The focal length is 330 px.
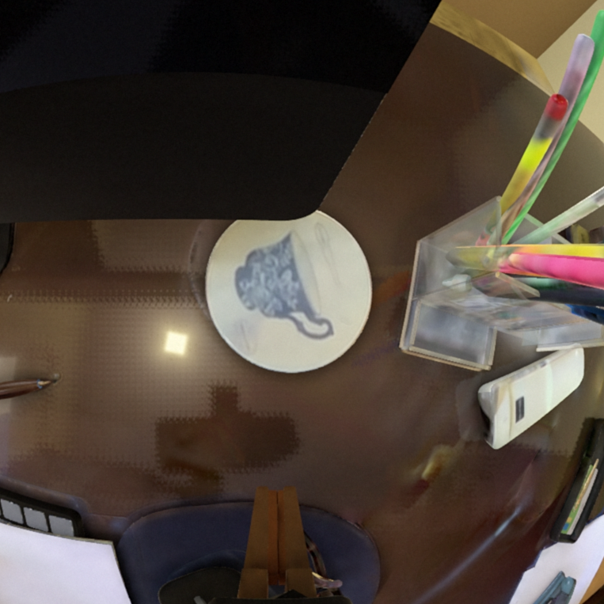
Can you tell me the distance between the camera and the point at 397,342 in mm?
208

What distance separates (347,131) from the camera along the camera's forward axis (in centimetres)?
7.1

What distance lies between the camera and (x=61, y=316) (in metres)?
0.16

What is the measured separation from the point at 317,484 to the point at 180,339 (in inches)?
4.75

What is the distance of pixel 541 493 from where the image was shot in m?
0.23

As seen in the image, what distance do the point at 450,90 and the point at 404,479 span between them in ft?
1.13

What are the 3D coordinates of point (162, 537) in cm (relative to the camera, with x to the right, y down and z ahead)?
(-7.9, 14.6, 15.3)

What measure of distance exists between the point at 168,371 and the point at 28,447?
0.11m

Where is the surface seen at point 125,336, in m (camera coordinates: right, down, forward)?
(-0.098, 0.021, 0.167)

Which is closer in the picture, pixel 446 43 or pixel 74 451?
pixel 74 451

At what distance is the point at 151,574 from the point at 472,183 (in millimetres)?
377

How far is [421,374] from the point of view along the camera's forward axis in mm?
210

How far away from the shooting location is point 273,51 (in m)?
0.05

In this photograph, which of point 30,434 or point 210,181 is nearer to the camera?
point 210,181

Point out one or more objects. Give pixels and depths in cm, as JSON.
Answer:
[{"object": "white round coaster", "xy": [281, 268], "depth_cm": 18.9}, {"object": "clear plastic desk organizer", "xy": [465, 302], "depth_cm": 18.5}]

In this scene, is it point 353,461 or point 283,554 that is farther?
point 353,461

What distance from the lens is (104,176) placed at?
0.08 metres

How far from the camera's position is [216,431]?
17.4cm
